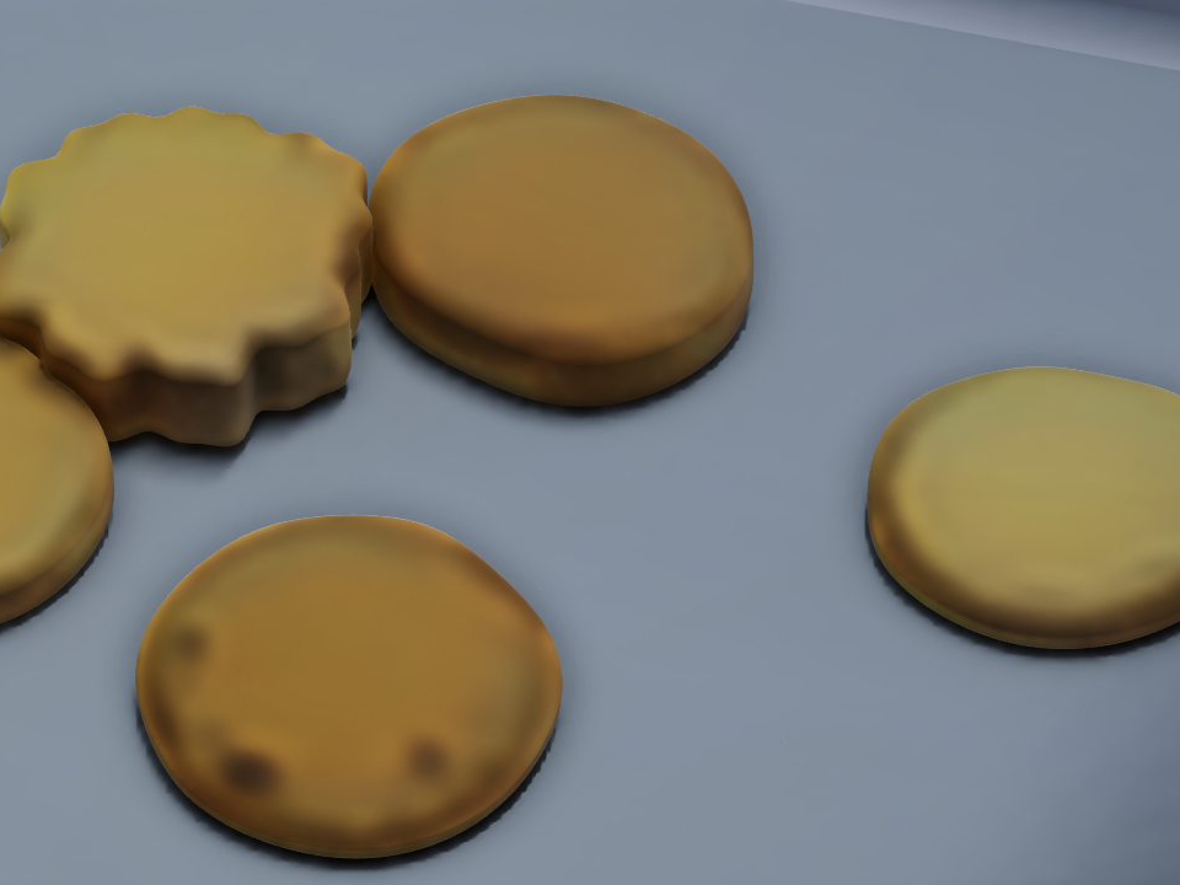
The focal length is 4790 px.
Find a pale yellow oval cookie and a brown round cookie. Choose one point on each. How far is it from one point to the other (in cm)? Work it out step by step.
Pale yellow oval cookie: pixel (1159, 518), depth ≈ 51.6 cm
Brown round cookie: pixel (542, 203), depth ≈ 54.5 cm
Gap across the image ≈ 7.5 cm
Depth gap = 54.5 − 51.6 = 2.9 cm
Total distance = √(gap across the image² + depth gap²) = √(7.5² + 2.9²) = 8.0 cm
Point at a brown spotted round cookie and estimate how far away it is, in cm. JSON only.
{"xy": [384, 664], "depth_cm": 50.1}
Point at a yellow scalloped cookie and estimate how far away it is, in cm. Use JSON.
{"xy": [119, 235], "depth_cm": 53.8}
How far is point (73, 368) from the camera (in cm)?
52.8
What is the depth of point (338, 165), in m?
0.55
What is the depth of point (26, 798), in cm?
50.0
